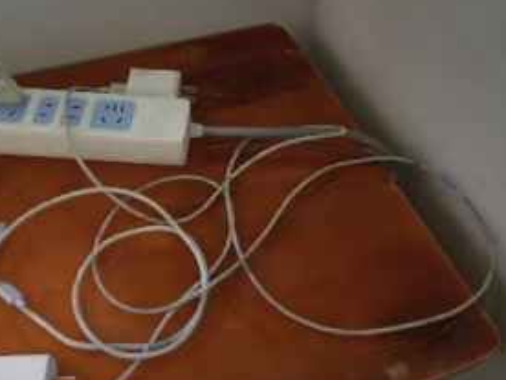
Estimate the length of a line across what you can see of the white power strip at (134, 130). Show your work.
True span ≈ 5.9 cm
Opposite edges: (132, 163), (137, 95)
Span in the image = sqrt((137 - 132)^2 + (163 - 95)^2) = 68 px
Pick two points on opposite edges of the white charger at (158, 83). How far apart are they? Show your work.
True span ≈ 5.9 cm
Opposite edges: (128, 80), (193, 87)
Span in the image = sqrt((193 - 128)^2 + (87 - 80)^2) = 65 px
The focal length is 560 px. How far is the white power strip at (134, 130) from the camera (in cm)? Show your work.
Depth = focal length * true span / span in the image = 560 * 5.9 / 68 = 48.6 cm
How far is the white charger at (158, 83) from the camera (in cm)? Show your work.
Depth = focal length * true span / span in the image = 560 * 5.9 / 65 = 50.8 cm
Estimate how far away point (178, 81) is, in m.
0.511
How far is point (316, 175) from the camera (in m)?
0.475
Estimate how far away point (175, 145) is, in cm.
46.1
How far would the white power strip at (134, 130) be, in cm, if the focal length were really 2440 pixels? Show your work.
Depth = focal length * true span / span in the image = 2440 * 5.9 / 68 = 211.7 cm
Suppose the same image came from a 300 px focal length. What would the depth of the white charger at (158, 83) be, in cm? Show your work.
Depth = focal length * true span / span in the image = 300 * 5.9 / 65 = 27.2 cm
